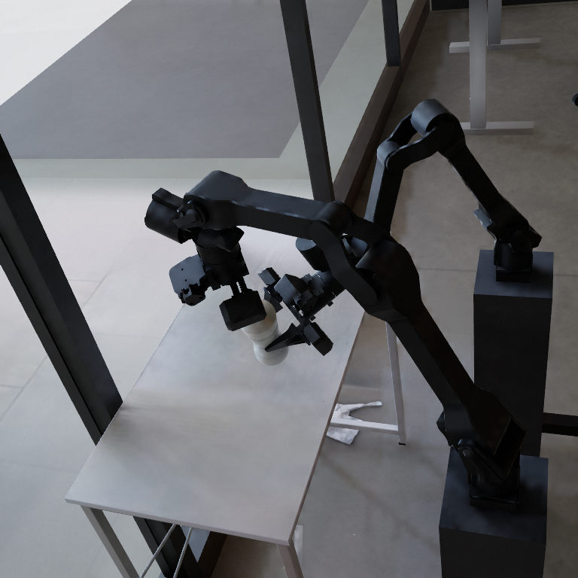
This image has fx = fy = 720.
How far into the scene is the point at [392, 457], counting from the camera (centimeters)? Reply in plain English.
The depth is 206 cm.

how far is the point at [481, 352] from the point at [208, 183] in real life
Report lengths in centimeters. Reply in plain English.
It comes to 75 cm.

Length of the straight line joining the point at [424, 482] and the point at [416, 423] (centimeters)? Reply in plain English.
approx 21 cm

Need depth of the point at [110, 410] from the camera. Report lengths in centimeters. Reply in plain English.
Estimated at 137 cm.

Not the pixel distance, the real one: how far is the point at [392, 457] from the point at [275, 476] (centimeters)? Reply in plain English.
Best guess: 96 cm.

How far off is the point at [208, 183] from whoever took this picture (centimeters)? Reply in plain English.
Roughly 94 cm from the viewpoint.

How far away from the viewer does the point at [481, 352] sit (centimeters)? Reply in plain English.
Roughly 144 cm.

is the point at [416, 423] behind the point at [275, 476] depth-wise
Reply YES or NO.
YES

